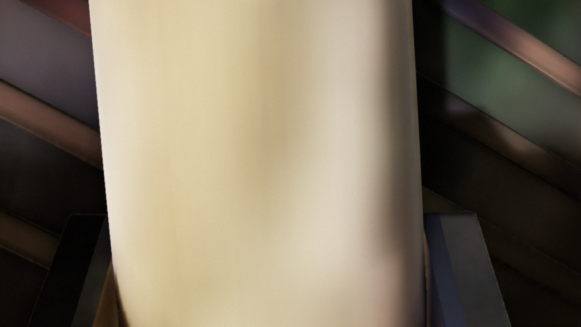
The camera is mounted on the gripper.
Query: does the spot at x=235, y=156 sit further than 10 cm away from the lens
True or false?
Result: false
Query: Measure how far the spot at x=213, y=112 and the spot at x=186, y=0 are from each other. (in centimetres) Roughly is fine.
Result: about 1 cm
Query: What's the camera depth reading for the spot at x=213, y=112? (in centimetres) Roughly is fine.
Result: about 7 cm
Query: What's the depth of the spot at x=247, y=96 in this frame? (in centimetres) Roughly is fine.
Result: about 7 cm
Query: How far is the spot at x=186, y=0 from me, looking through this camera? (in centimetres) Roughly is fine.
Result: about 7 cm
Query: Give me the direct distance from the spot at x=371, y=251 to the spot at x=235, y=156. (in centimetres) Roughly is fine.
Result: about 2 cm
